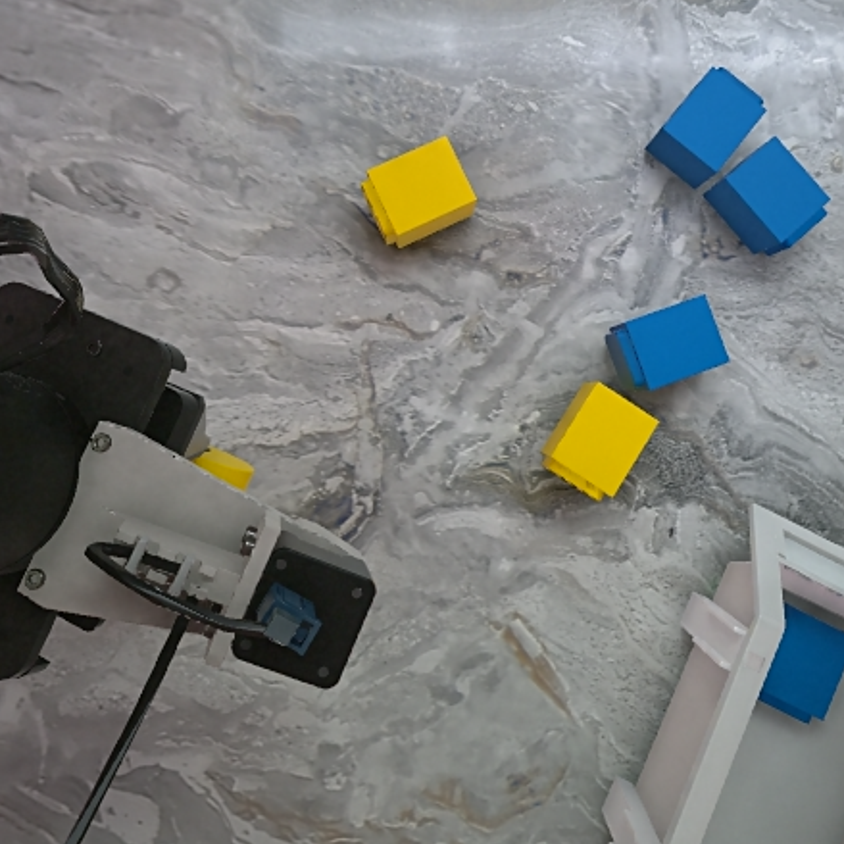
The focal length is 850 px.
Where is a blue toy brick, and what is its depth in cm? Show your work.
Location: (769, 218)
Endpoints: (738, 164), (801, 237)
Apparent size = sqrt((801 - 738)^2 + (237 - 164)^2) = 96 px
Actual size: about 4.4 cm
Distance = focal length * actual size / apparent size = 850 * 4.4 / 96 = 39.0 cm
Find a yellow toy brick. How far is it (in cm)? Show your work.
Location: (604, 435)
Endpoints: (570, 484), (624, 398)
Apparent size = sqrt((624 - 570)^2 + (484 - 398)^2) = 102 px
Actual size: about 4.4 cm
Distance = focal length * actual size / apparent size = 850 * 4.4 / 102 = 36.7 cm
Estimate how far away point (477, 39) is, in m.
0.42
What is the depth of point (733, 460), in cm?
40.4
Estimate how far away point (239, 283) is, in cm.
39.5
